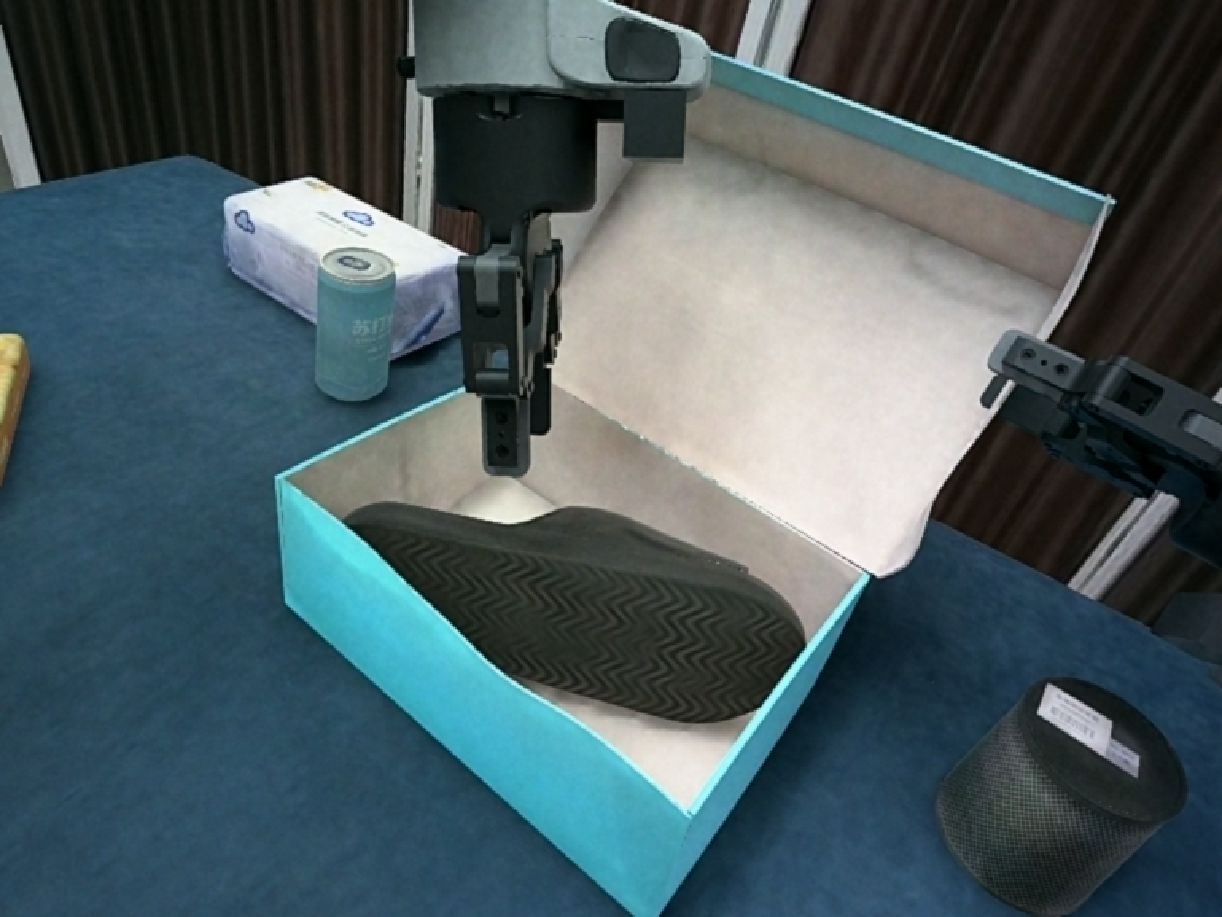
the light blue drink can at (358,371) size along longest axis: 4.8 inches.
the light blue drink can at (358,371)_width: 2.2 inches.
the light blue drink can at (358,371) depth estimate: 25.8 inches.
